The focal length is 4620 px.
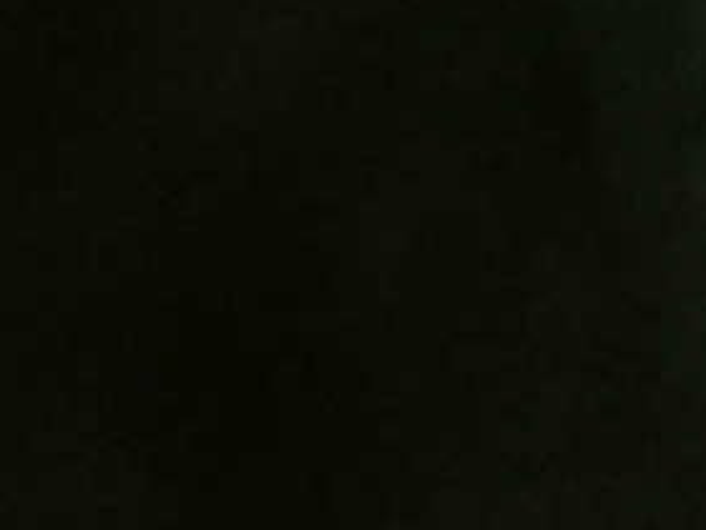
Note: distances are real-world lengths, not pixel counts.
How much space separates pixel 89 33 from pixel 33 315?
0.26 metres

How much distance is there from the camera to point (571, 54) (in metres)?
4.06

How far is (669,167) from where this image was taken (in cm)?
404.4

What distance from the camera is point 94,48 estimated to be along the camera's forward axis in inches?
157.26

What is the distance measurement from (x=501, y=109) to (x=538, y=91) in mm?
38

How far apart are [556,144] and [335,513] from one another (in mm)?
388

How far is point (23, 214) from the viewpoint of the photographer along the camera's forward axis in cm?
394.6

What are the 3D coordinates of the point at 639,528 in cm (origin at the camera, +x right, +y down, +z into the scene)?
(24.5, 22.6, 395.4)

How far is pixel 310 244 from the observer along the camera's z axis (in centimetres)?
397.7

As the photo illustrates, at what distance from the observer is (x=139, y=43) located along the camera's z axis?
4.00m

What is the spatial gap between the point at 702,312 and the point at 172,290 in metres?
0.46

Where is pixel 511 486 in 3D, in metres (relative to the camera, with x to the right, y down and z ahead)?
(0.135, 0.189, 3.947)

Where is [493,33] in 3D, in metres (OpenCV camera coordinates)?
(0.123, -0.202, 4.052)

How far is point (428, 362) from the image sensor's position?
3965mm

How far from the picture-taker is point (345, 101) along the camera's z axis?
13.175 ft

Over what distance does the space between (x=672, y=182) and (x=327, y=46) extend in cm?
32.3

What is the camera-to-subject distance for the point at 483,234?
13.132 feet
